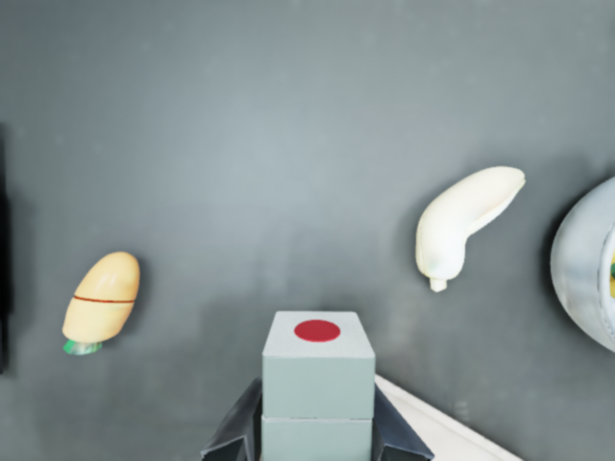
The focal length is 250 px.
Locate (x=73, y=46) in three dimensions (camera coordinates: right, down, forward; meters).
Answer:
(-0.163, -0.129, 0.175)

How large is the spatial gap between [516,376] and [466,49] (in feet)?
0.778

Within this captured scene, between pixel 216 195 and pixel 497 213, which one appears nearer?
pixel 497 213

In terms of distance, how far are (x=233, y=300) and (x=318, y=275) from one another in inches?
2.60

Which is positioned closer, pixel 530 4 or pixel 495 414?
pixel 530 4

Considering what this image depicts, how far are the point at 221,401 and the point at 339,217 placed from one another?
6.56 inches

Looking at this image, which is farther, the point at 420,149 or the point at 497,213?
the point at 420,149

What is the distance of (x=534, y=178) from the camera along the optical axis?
0.176 metres

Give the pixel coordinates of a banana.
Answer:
(435, 245)

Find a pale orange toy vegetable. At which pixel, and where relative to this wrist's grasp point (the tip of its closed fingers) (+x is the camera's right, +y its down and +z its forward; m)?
[82,326], offset (-0.142, -0.011, 0.038)

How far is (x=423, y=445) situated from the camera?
0.081 meters

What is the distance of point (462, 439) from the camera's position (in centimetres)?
18.8

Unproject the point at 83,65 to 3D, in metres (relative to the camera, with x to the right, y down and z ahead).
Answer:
(-0.157, -0.116, 0.176)

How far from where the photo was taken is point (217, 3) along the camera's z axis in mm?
172

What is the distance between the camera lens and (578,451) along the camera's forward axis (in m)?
0.190

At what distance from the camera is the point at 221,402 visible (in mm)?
192

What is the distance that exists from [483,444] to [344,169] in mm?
217

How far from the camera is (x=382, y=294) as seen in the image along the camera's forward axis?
0.603 feet

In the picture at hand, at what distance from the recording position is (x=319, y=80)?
6.84 inches
